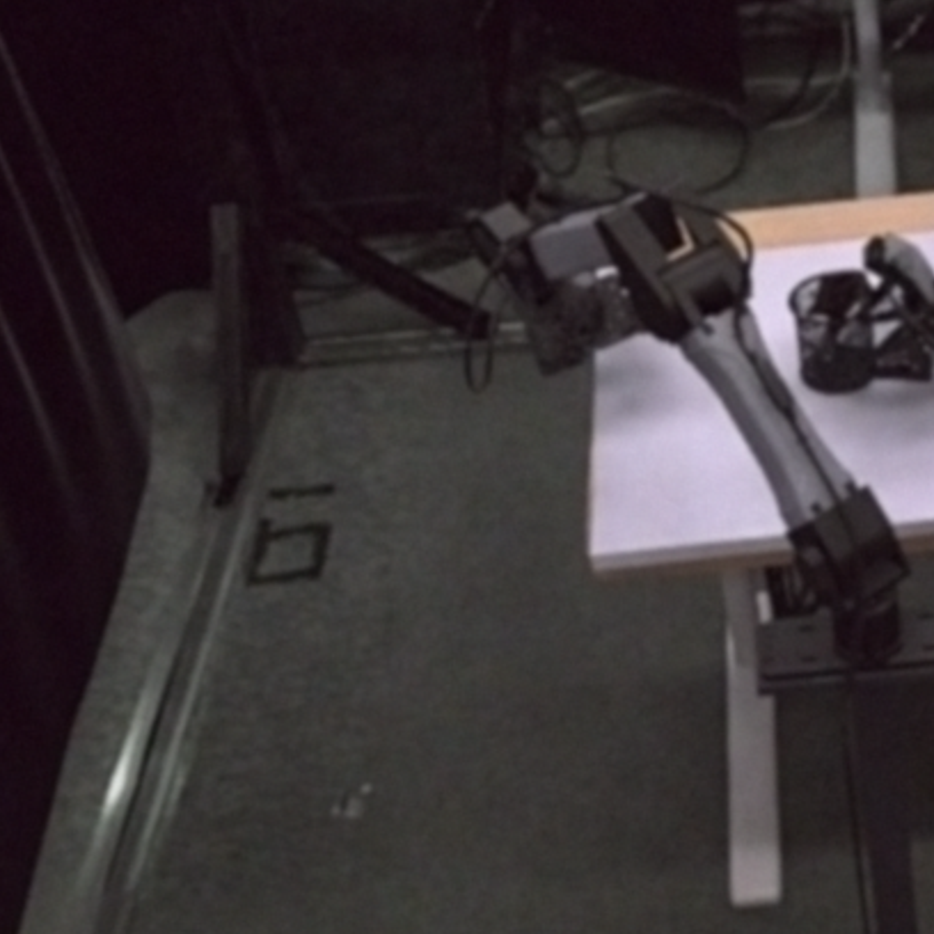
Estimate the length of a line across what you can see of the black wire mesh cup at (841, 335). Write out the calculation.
True span ≈ 8.1 cm
Endpoints: (796, 334), (874, 337)
Span in the image = √((874 − 796)² + (337 − 334)²) = 78 px
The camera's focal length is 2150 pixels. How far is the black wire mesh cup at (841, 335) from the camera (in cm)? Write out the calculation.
Depth = focal length × true span ÷ span in the image = 2150 × 8.1 ÷ 78 = 223.3 cm
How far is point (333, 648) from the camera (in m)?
2.97
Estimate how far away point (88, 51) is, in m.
3.23
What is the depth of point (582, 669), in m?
2.88
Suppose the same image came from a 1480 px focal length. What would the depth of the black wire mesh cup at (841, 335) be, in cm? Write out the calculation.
Depth = focal length × true span ÷ span in the image = 1480 × 8.1 ÷ 78 = 153.7 cm
